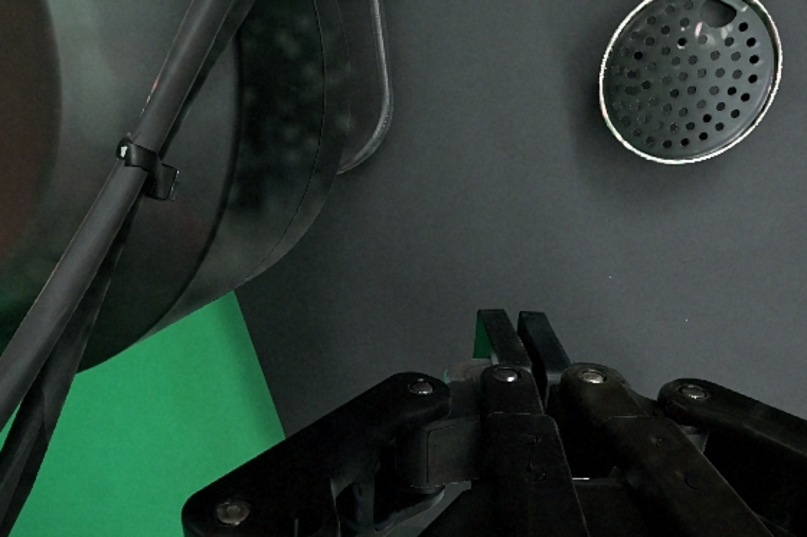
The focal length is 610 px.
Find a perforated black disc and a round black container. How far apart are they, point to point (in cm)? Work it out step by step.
Perforated black disc: at (765, 77), depth ≈ 31.9 cm
Round black container: at (755, 3), depth ≈ 30.7 cm
Difference across the image ≈ 3.4 cm
Depth difference = 31.9 - 30.7 = 1.2 cm
Total distance = √(difference across the image² + depth difference²) = √(3.4² + 1.2²) = 3.6 cm
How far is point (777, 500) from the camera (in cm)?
10.9
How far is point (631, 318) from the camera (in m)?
0.405
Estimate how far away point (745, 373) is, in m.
0.404
